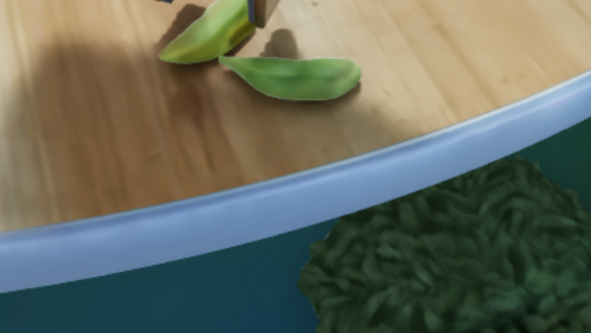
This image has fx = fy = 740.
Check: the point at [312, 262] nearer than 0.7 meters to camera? yes
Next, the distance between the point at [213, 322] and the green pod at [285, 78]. ~0.179 meters
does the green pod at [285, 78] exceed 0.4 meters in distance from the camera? no
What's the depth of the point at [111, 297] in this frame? ~0.367 meters
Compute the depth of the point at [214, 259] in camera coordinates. ~0.398 meters
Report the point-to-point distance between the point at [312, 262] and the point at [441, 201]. ~0.083 meters
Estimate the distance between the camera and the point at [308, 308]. ~0.392 meters
